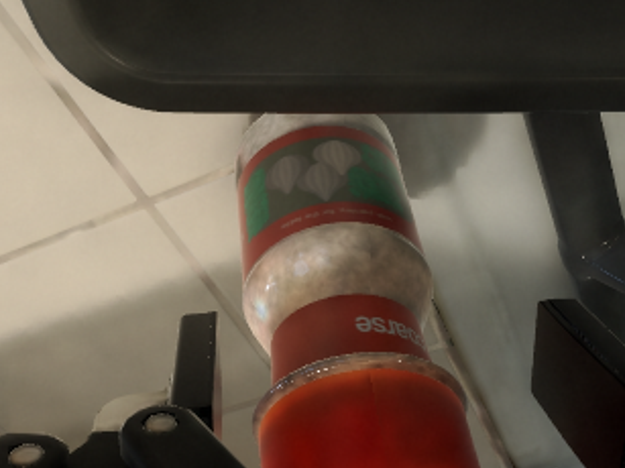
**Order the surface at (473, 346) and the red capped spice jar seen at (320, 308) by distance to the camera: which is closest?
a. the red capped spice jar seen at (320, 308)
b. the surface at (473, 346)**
a

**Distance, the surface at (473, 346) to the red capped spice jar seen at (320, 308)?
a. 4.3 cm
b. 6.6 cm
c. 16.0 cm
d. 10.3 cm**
c

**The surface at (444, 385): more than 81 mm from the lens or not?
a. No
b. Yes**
b

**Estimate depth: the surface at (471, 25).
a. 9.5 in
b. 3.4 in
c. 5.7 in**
c

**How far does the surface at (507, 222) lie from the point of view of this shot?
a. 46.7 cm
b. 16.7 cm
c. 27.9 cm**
c

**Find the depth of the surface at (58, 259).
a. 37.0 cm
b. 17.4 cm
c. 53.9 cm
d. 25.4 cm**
d

